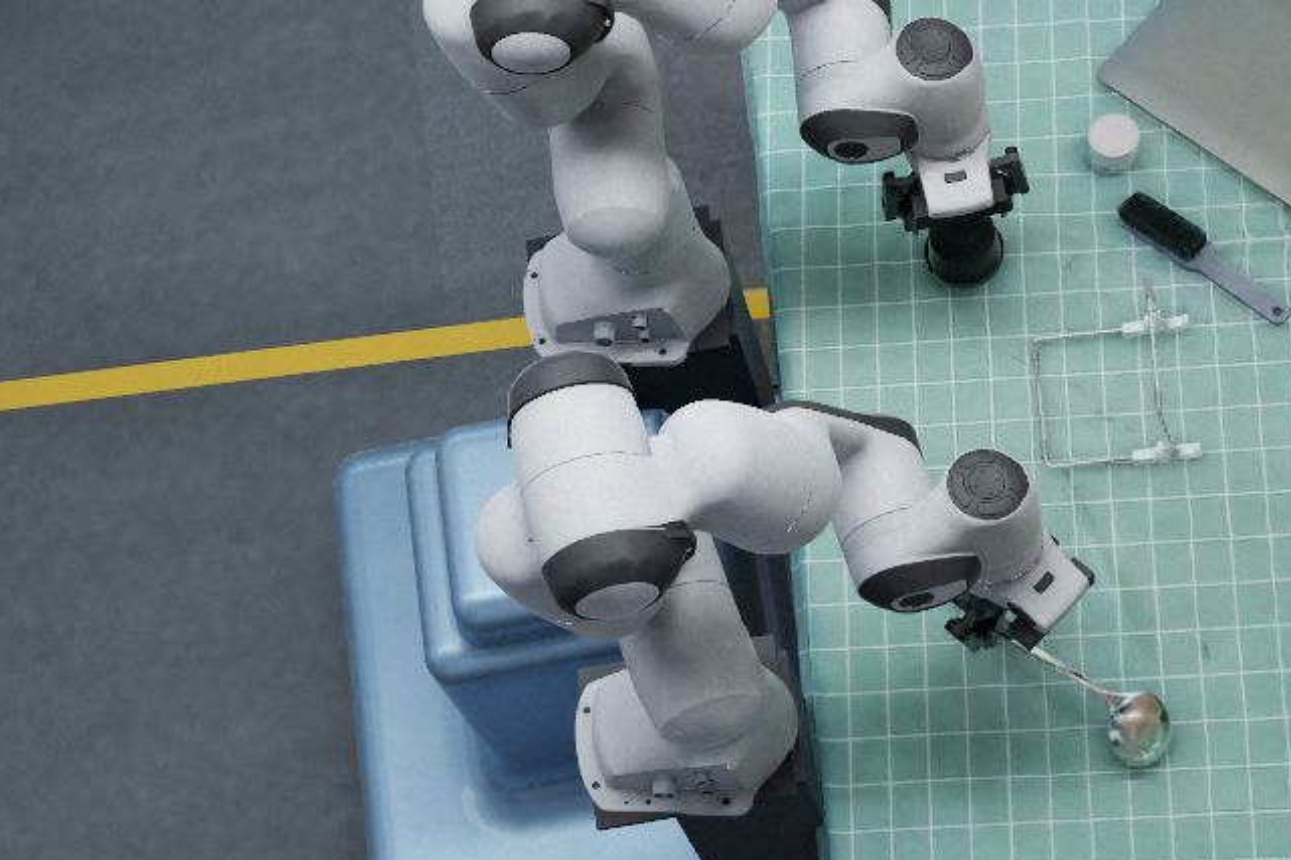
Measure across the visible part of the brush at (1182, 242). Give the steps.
Physical size ≈ 21.0 cm
Endpoints: (1124, 203), (1290, 314)
Size in pixels = √((1290 - 1124)² + (314 - 203)²) = 200 px
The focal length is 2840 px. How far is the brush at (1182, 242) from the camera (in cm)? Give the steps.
Depth = focal length × physical size / size in pixels = 2840 × 21.0 / 200 = 298.2 cm
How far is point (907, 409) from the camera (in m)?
2.95
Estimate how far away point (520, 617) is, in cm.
291.2
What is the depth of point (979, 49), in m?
3.10
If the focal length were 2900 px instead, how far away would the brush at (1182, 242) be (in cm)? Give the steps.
Depth = focal length × physical size / size in pixels = 2900 × 21.0 / 200 = 304.5 cm
